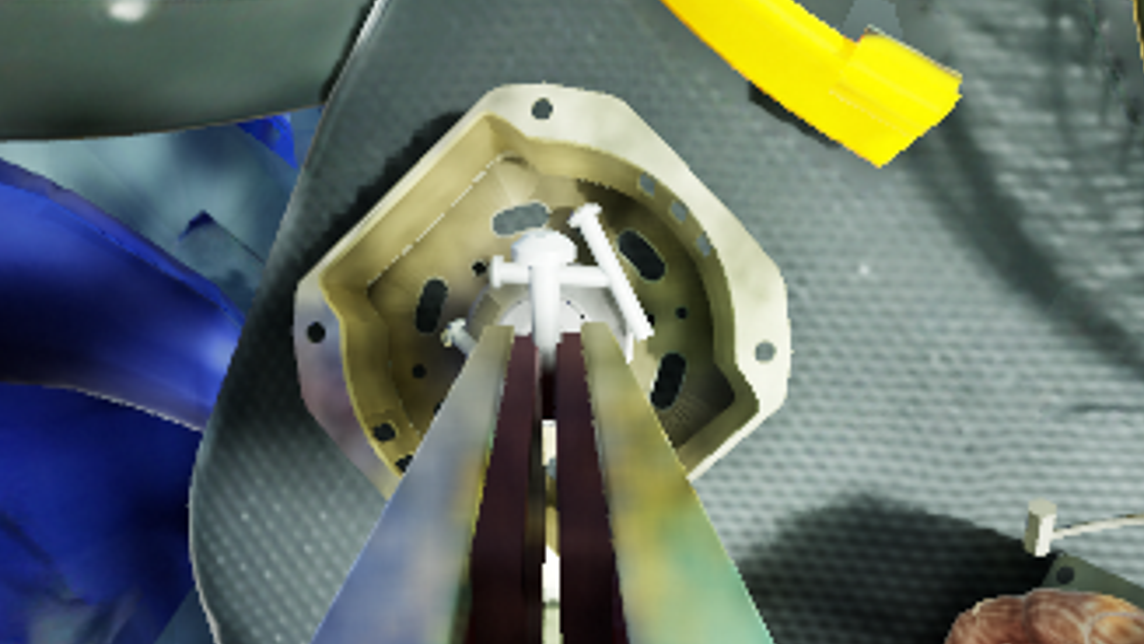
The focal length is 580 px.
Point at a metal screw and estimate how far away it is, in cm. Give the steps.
Location: (613, 274)
Edge pixels: (579, 206), (638, 339)
Apparent size = √((638 − 579)² + (339 − 206)²) = 145 px
True size ≈ 3.5 cm
Depth = focal length × true size / apparent size = 580 × 3.5 / 145 = 14.0 cm
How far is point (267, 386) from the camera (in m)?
0.161
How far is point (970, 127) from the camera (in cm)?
14.1
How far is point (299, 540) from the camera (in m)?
0.163
